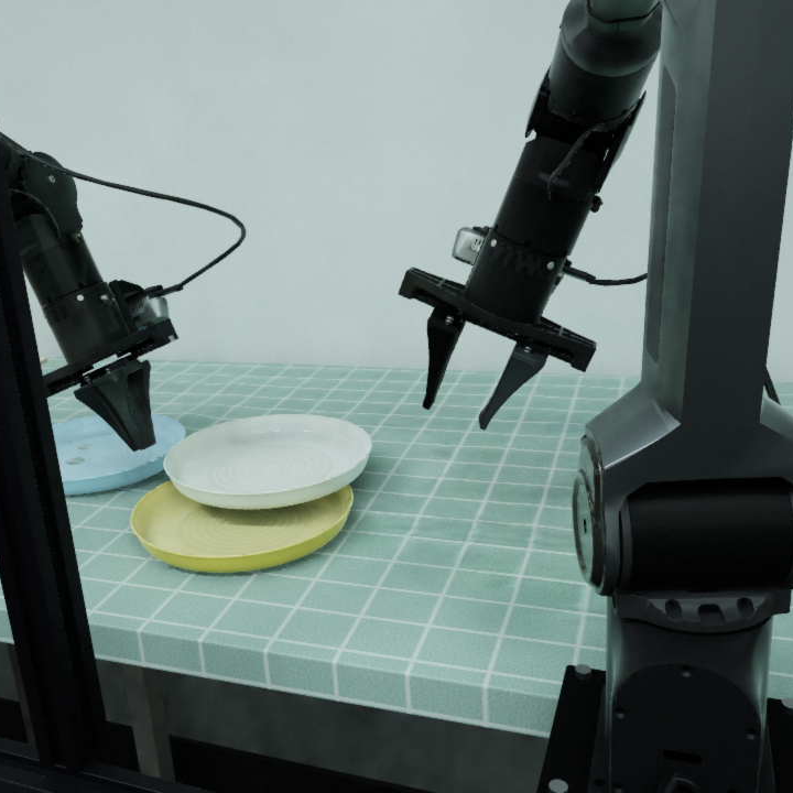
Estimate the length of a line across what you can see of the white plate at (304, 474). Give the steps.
True size ≈ 18.2 cm
Edge pixels: (167, 474), (371, 448)
Apparent size = √((371 − 167)² + (474 − 448)²) = 206 px
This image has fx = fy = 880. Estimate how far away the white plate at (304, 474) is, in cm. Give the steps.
Depth = focal length × true size / apparent size = 880 × 18.2 / 206 = 77.7 cm
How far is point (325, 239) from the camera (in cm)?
111.6
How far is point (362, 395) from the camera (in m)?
1.04
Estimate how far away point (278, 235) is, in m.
1.14
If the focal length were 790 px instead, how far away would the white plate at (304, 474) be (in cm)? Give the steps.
Depth = focal length × true size / apparent size = 790 × 18.2 / 206 = 69.8 cm
